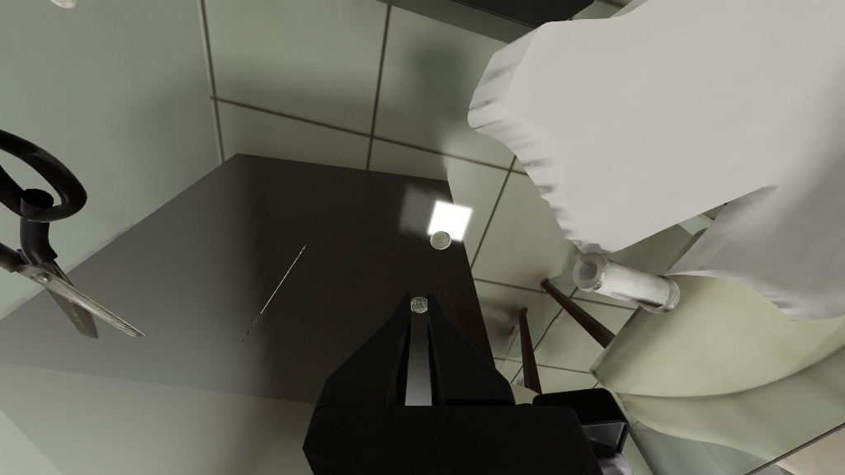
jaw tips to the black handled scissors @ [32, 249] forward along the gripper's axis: 0.5 cm
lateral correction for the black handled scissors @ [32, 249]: left
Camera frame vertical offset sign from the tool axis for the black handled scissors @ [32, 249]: up
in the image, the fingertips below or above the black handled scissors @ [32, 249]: below
